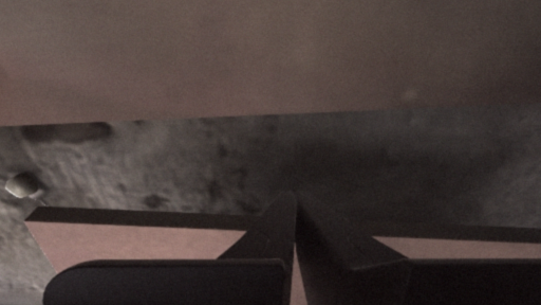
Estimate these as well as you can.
From the fingertips, the distance to the grey pebble at pixel [17, 184] comes to 0.147 m.
